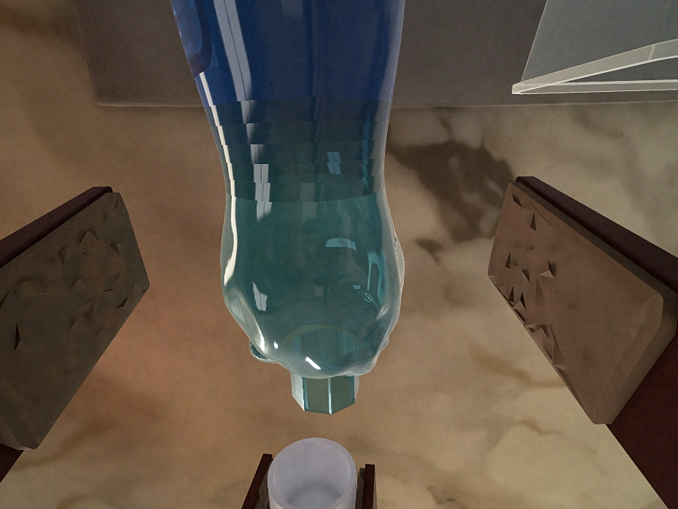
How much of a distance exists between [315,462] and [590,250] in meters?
0.13

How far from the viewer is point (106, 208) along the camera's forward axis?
0.07 meters

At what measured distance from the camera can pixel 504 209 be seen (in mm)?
74

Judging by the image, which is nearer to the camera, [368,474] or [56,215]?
[56,215]

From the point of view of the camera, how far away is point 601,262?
0.05 metres

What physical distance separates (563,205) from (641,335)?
0.03 meters

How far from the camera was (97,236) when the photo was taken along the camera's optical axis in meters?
0.06

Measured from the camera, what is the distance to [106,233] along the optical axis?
0.216ft

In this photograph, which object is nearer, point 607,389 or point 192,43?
point 607,389

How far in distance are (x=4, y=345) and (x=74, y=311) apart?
13 mm

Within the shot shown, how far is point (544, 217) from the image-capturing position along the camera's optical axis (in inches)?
2.42

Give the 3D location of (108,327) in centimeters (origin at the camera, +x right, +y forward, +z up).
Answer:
(-4.1, 6.5, -1.3)

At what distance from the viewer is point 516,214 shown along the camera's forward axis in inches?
2.72

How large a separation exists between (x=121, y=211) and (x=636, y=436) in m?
0.09

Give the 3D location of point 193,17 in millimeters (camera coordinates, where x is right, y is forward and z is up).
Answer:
(-30, 75, 48)

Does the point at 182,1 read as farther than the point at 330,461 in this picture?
No

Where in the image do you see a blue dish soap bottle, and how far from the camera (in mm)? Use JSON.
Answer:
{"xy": [333, 232], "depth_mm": 85}

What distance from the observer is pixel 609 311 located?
47mm
